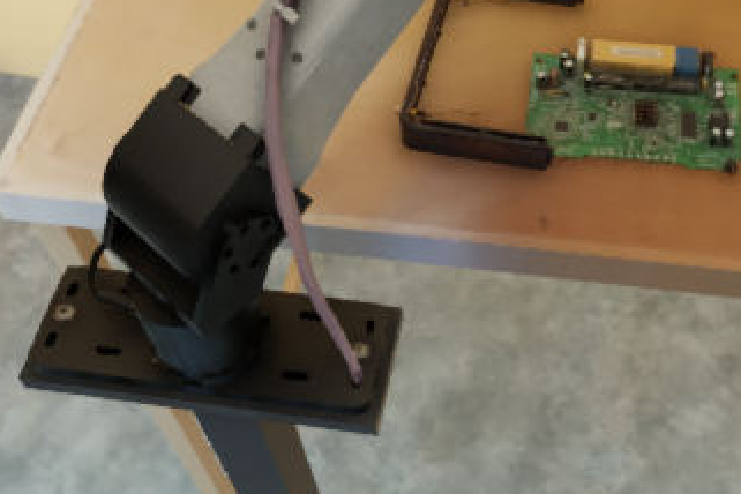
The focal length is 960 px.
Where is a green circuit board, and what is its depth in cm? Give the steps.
Position in the image: (608, 116)
Edges: (529, 93), (740, 113)
Apparent size = sqrt((740 - 529)^2 + (113 - 93)^2) = 212 px
Real size: about 14.9 cm
Depth = focal length * real size / apparent size = 960 * 14.9 / 212 = 67.5 cm
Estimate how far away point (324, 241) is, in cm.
64.1
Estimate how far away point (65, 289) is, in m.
0.573
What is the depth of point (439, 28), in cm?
72.1
